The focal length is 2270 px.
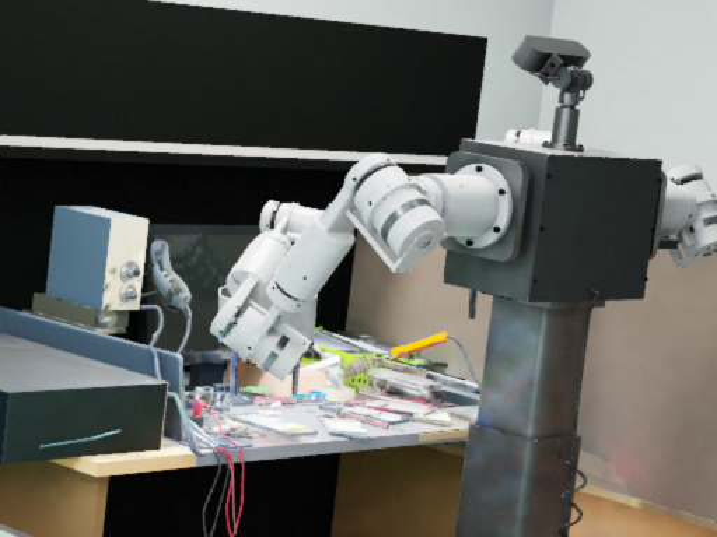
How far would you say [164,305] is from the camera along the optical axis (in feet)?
12.678

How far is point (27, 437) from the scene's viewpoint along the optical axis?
339.8cm

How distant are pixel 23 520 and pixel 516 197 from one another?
947 mm

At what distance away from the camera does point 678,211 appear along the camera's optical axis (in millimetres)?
3814

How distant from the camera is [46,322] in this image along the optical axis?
382.4 centimetres

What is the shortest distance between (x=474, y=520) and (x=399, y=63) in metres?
1.305

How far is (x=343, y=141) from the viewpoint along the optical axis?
15.016ft

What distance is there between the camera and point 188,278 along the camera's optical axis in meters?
4.030

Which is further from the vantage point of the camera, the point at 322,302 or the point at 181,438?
the point at 322,302

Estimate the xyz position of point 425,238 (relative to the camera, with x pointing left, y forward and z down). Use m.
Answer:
(-0.097, 3.304, -0.044)

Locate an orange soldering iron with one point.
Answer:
(426, 343)

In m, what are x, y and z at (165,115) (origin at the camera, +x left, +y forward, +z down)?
(0.358, 4.210, -0.285)

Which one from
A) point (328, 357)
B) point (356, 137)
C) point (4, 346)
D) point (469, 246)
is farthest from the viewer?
point (356, 137)

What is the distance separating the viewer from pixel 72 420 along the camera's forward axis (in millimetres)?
3458

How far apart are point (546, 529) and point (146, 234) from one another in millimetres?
843

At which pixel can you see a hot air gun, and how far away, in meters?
(168, 277), 3.859 meters

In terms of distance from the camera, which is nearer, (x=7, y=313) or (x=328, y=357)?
(x=7, y=313)

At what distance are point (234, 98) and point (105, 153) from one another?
499mm

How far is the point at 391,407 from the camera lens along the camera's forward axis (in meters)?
4.193

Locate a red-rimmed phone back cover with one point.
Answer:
(408, 410)

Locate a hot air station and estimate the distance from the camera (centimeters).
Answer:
[107,244], 379.6 centimeters
